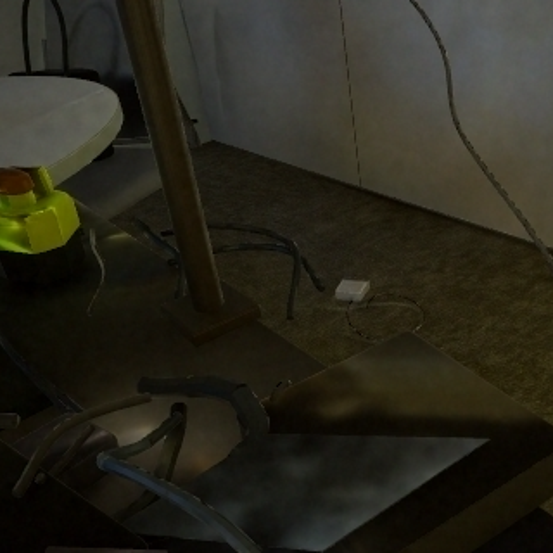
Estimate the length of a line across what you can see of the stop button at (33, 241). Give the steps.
True size ~ 10.4 cm
Edge pixels: (8, 167), (47, 283)
Size in the image = sqrt((47 - 8)**2 + (283 - 167)**2) = 122 px
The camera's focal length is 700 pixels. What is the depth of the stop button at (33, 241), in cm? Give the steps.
Distance = focal length * true size / size in the image = 700 * 10.4 / 122 = 59.7 cm
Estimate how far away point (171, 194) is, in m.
0.470
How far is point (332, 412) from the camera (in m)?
0.368
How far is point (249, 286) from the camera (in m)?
2.174
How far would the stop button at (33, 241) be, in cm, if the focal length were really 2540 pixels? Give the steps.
Distance = focal length * true size / size in the image = 2540 * 10.4 / 122 = 216.5 cm
